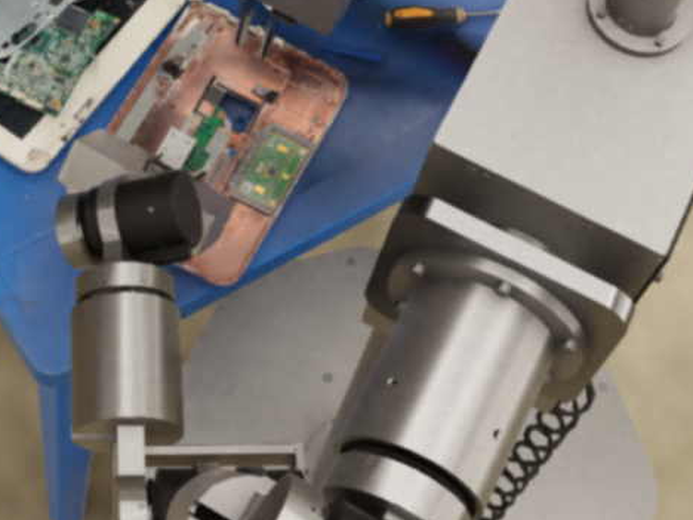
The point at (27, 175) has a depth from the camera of 1.82 metres.
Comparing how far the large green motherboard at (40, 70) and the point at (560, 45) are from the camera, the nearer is the point at (560, 45).
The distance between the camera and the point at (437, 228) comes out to 1.12 metres.
